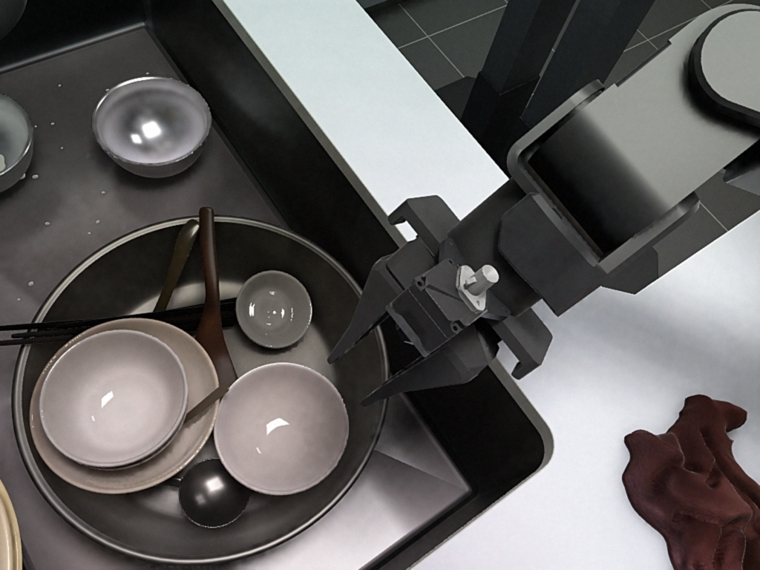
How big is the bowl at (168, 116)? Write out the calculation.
Actual span ≈ 12.3 cm
Edge pixels: (100, 98), (202, 149)
Span in the image = √((202 - 100)² + (149 - 98)²) = 114 px
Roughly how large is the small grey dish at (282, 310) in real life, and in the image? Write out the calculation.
Actual span ≈ 7.5 cm
Edge pixels: (274, 271), (274, 348)
Span in the image = 348 - 271 = 77 px
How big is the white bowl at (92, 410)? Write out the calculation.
Actual span ≈ 11.3 cm
Edge pixels: (83, 339), (143, 457)
Span in the image = √((143 - 83)² + (457 - 339)²) = 132 px
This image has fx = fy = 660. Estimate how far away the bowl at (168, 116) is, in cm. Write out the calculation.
Depth = focal length · actual span / span in the image = 660 · 12.3 / 114 = 71.2 cm
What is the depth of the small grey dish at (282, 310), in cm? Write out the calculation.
Depth = focal length · actual span / span in the image = 660 · 7.5 / 77 = 64.3 cm
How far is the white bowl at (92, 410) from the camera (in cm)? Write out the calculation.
Depth = focal length · actual span / span in the image = 660 · 11.3 / 132 = 56.5 cm
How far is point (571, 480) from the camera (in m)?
0.444
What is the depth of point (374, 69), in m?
0.587
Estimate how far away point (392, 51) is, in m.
0.600
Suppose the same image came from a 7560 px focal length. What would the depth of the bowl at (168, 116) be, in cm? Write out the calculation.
Depth = focal length · actual span / span in the image = 7560 · 12.3 / 114 = 815.7 cm
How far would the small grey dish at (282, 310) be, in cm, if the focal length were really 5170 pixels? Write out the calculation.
Depth = focal length · actual span / span in the image = 5170 · 7.5 / 77 = 503.6 cm
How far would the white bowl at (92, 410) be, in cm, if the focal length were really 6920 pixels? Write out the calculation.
Depth = focal length · actual span / span in the image = 6920 · 11.3 / 132 = 592.4 cm
